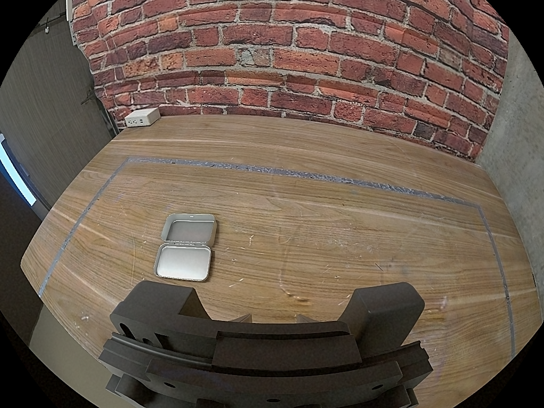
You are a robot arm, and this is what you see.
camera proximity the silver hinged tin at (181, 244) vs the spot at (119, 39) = The silver hinged tin at (181, 244).
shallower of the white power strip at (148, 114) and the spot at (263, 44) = The spot at (263, 44).
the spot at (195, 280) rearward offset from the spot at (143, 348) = 0.238 meters.
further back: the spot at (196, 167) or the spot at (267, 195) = The spot at (196, 167).
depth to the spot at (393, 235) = 0.327 meters.
